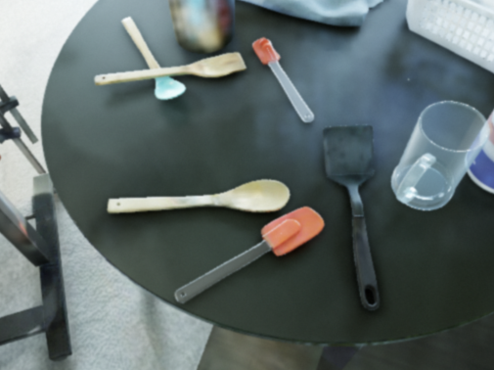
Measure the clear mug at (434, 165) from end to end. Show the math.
Actual span ≈ 16.9 cm
Endpoints: (413, 207), (465, 104)
Span in the image = √((465 - 413)² + (207 - 104)²) = 115 px
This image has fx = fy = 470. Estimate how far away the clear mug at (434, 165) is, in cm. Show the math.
Distance = focal length · actual span / span in the image = 470 · 16.9 / 115 = 69.1 cm
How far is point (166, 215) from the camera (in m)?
0.788
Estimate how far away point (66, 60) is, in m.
1.015
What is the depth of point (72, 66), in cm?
100.3
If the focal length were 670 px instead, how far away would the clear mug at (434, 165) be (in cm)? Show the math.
Distance = focal length · actual span / span in the image = 670 · 16.9 / 115 = 98.5 cm
